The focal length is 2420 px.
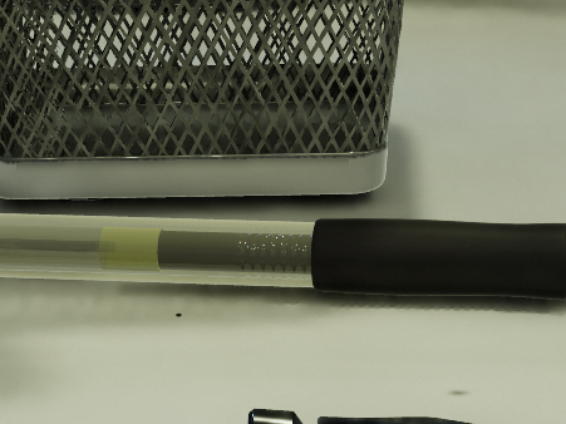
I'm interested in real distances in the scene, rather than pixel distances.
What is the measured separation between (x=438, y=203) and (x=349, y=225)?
5.3 centimetres

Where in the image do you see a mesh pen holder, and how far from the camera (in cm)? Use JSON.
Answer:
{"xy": [79, 141], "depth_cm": 40.9}

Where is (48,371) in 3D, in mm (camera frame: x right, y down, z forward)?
(-33, 22, 336)

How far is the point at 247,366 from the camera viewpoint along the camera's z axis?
0.34m

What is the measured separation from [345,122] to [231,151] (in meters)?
0.03

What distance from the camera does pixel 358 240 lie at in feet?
1.18

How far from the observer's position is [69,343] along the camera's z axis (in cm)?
34.7

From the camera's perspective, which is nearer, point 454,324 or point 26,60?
point 454,324

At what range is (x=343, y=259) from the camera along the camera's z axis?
14.18 inches

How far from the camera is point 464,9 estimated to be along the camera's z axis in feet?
1.88

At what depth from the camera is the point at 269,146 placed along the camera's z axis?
409 mm

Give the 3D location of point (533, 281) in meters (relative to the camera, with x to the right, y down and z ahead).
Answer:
(0.037, 0.010, 0.357)

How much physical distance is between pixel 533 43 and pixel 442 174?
0.367 feet

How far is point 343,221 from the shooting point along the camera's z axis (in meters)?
0.36

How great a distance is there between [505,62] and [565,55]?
0.047ft

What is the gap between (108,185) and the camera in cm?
41.1

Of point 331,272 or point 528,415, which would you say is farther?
point 331,272

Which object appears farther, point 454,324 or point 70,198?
point 70,198
